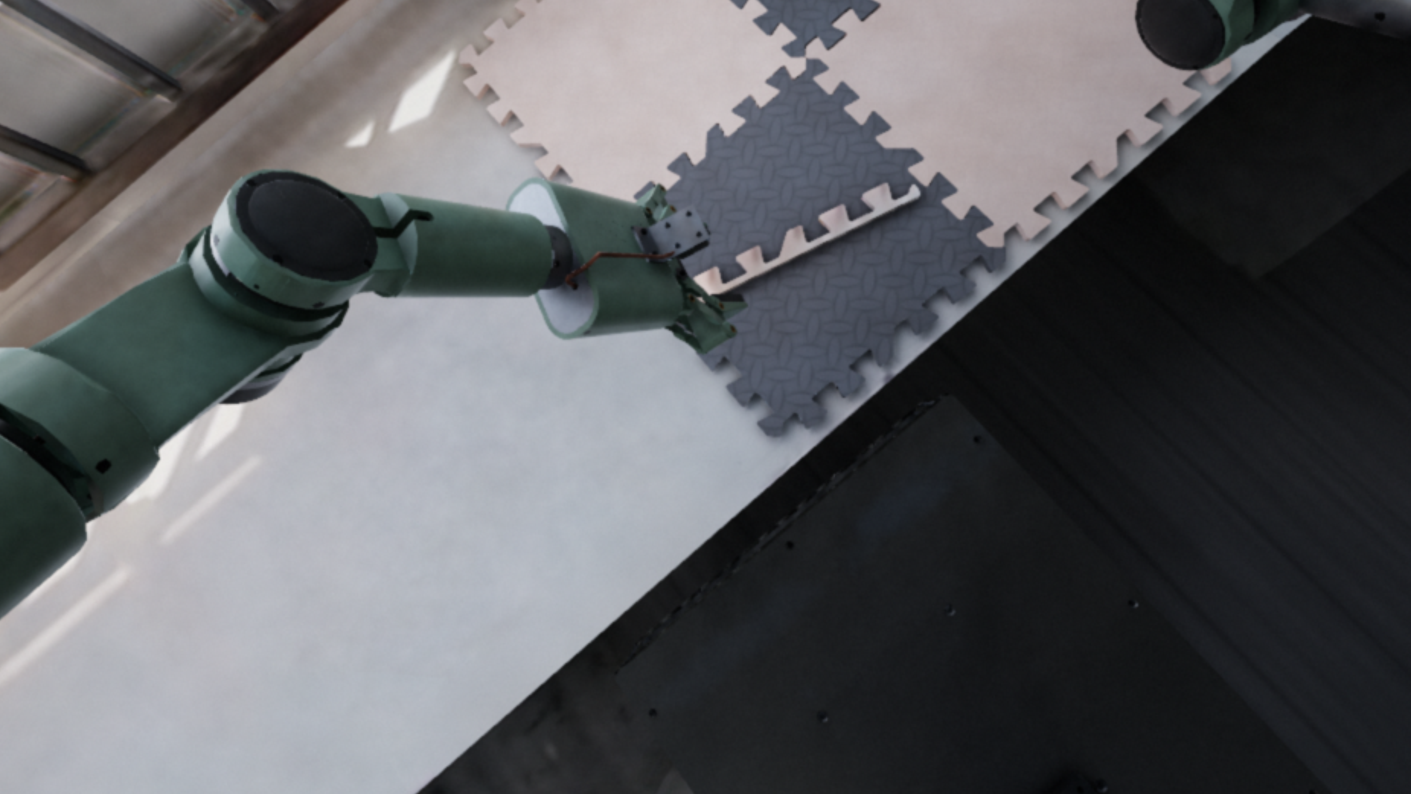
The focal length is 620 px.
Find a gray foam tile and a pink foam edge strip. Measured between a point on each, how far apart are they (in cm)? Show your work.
Gray foam tile: at (881, 278), depth ~ 60.4 cm
Pink foam edge strip: at (788, 253), depth ~ 61.4 cm
Offset in the image plane ~ 9.2 cm
Depth offset = 61.4 - 60.4 = 1.0 cm
Total distance = sqrt(offset in the image plane**2 + depth offset**2) = sqrt(9.2**2 + 1.0**2) = 9.3 cm
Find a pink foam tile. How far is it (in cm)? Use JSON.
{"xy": [585, 70], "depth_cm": 69.4}
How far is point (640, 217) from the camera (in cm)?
42.7
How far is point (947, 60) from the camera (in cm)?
63.1
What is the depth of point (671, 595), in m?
1.11
